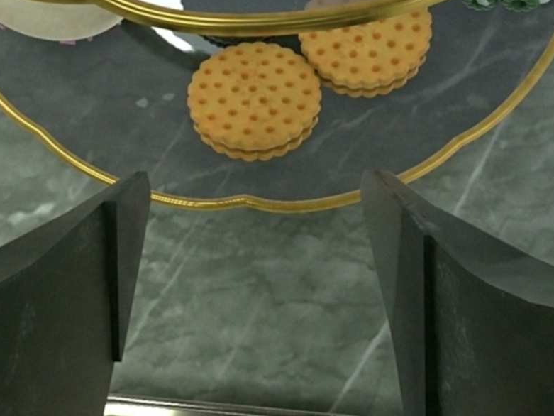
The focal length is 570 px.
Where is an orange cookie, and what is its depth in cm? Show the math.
Position in the image: (245, 99)
Opposite edges: (188, 104), (321, 98)
Size in pixels = √((321 - 188)² + (104 - 98)²) = 133 px
Physical size ≈ 4.7 cm
Depth = focal length · physical size / size in pixels = 570 · 4.7 / 133 = 20.1 cm
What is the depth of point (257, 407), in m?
0.20
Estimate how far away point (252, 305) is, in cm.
21.4
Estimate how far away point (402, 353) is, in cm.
11.8
